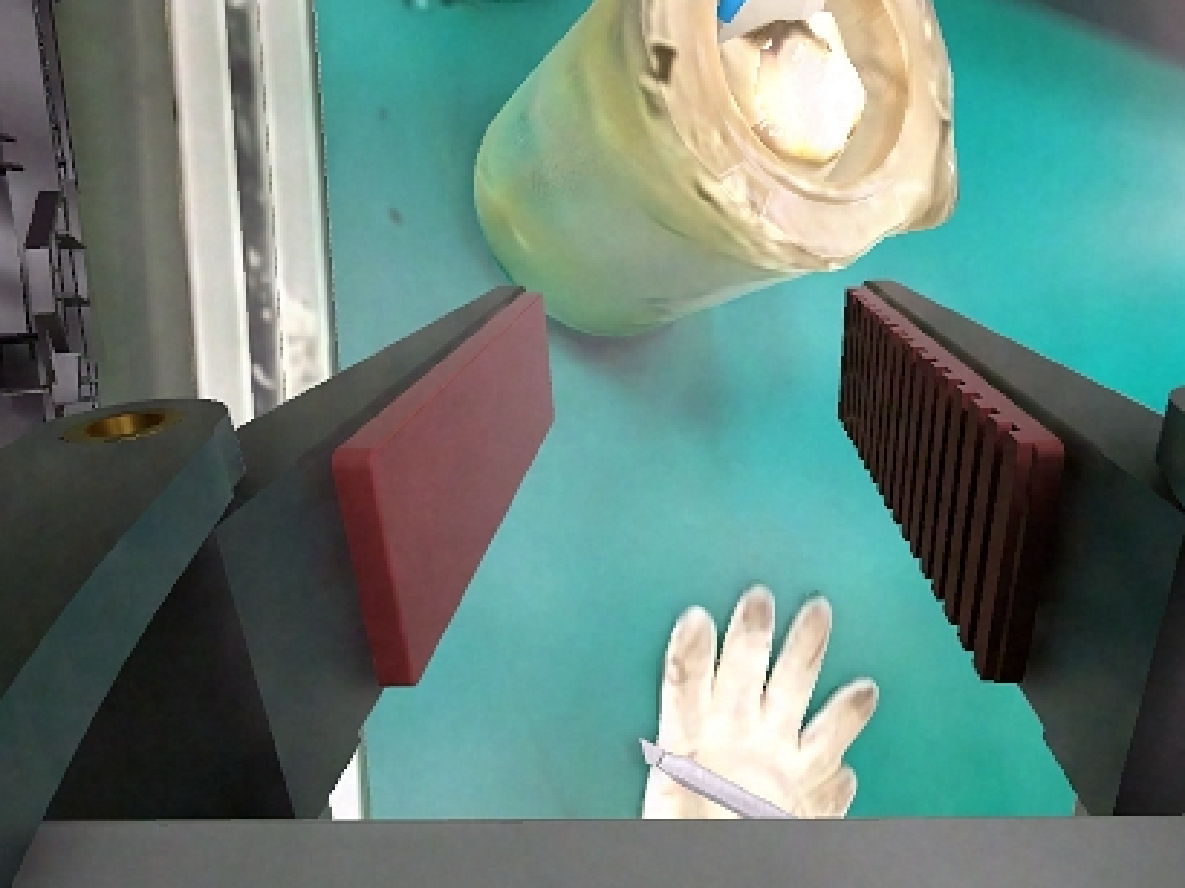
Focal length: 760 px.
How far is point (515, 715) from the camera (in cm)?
33.9
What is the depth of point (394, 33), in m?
0.319
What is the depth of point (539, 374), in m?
0.115
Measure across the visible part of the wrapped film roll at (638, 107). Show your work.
True size ≈ 18.0 cm
Endpoints: (477, 159), (936, 12)
Apparent size = √((936 - 477)² + (159 - 12)²) = 482 px
